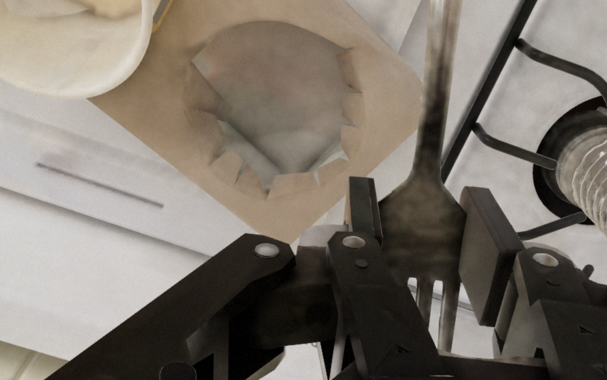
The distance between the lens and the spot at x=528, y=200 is 0.444 metres.
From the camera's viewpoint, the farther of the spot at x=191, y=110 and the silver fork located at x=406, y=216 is the spot at x=191, y=110.
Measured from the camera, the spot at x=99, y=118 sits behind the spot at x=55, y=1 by 0.089 metres.
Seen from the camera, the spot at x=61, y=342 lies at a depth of 0.357 metres.
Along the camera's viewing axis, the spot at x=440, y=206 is 0.161 metres out.
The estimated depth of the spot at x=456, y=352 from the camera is 0.419 metres.
